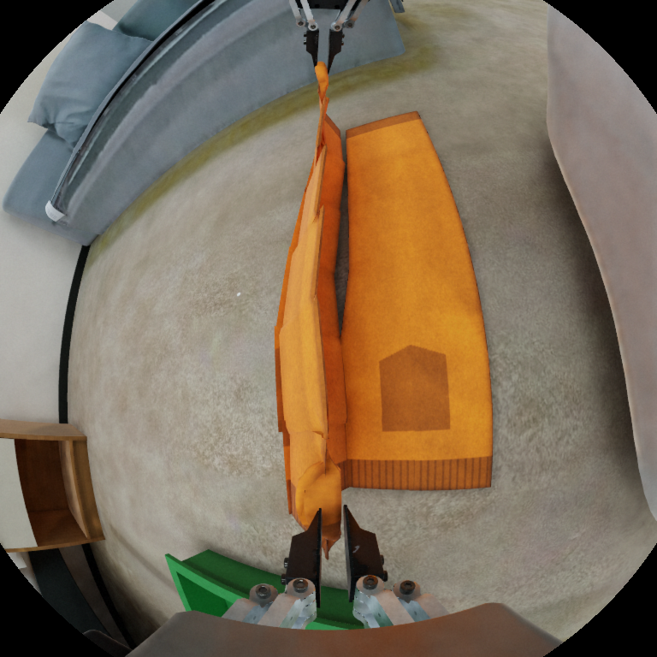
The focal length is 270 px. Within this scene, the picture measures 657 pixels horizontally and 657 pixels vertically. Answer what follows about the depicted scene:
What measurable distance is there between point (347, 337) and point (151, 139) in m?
0.735

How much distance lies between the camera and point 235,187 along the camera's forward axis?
16.73 inches

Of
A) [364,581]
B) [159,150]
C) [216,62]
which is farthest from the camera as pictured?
[159,150]

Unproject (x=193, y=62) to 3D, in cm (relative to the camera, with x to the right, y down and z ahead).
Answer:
(-27.2, -53.6, 30.5)

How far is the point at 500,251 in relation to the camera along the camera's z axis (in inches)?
8.86

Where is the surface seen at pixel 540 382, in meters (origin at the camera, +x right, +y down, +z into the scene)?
(0.192, 0.049, 0.189)

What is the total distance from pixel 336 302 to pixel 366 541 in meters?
0.230

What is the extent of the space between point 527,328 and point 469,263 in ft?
0.279

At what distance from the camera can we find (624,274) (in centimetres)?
9.6

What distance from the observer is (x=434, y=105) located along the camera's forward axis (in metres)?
0.285

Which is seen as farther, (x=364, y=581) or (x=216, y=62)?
(x=216, y=62)

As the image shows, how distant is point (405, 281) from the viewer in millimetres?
259

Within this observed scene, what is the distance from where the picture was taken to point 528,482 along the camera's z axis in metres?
0.173

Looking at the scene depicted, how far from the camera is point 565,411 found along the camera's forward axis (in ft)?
0.562

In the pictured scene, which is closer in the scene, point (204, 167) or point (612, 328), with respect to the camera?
point (612, 328)

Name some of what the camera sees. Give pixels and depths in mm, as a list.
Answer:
- trousers [409,340]: 247 mm

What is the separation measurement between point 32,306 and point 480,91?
164.0 cm

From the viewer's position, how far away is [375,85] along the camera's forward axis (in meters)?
0.342
